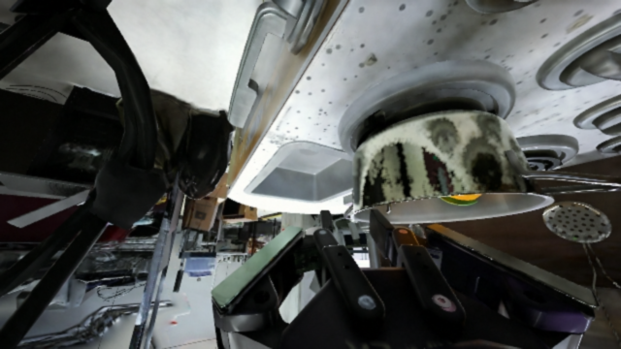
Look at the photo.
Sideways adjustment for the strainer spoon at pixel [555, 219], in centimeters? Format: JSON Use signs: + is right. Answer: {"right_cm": 25.5}
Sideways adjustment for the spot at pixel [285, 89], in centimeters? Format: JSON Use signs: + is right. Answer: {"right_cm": -5.6}
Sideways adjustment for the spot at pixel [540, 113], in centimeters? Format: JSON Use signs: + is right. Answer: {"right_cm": 16.0}
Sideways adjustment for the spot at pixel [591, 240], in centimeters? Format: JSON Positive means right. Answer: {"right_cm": 26.6}
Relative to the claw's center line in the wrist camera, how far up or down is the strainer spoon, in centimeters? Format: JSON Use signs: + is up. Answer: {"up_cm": -2.8}
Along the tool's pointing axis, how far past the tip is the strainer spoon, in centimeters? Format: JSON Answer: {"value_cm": 6.1}
